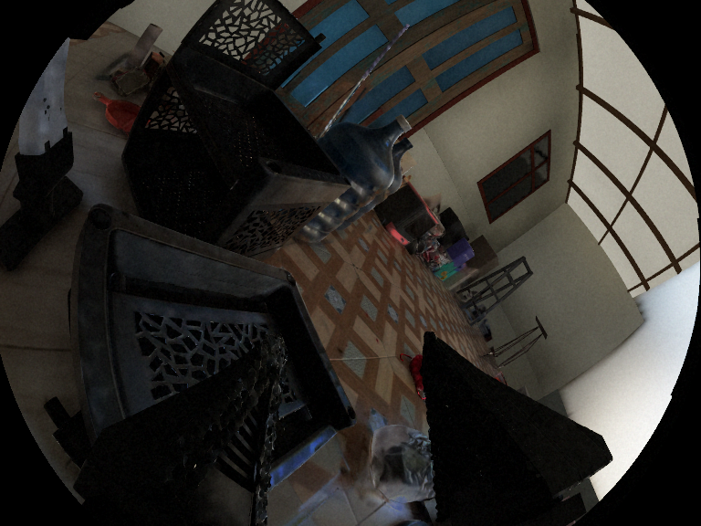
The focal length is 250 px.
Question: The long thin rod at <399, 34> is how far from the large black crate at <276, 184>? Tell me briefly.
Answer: Roughly 54.9 in in a straight line.

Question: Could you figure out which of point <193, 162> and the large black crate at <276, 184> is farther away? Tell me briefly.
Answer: point <193, 162>

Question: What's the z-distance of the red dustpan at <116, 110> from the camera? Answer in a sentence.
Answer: It's about 14.2 in away.

